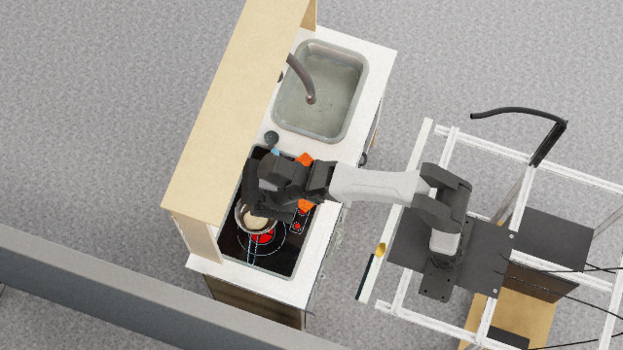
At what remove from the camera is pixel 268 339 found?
1814 millimetres

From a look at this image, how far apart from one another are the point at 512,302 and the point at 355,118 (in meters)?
0.794

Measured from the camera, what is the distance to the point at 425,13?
9.853ft

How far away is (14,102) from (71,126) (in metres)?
0.198

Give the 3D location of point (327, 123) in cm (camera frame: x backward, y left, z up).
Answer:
(-226.7, -3.8, 12.2)

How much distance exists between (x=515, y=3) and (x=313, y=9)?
1081 millimetres

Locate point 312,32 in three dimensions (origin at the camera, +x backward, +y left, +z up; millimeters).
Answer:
(-2273, -4, 343)

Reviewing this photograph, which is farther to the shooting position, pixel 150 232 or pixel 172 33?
pixel 172 33

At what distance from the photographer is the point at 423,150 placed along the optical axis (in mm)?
2862

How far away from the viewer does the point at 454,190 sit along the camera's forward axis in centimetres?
171.9

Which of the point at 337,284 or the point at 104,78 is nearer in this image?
the point at 337,284

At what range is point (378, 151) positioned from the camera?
2860 mm

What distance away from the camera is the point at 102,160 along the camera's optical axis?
2843 mm

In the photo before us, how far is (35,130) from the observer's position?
2.870m

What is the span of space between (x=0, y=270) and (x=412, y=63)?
137.1cm

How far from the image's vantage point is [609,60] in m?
2.958

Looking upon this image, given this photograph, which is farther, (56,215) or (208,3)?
(208,3)

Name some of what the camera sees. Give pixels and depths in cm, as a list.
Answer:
- utensil [269, 138]: 218.6 cm
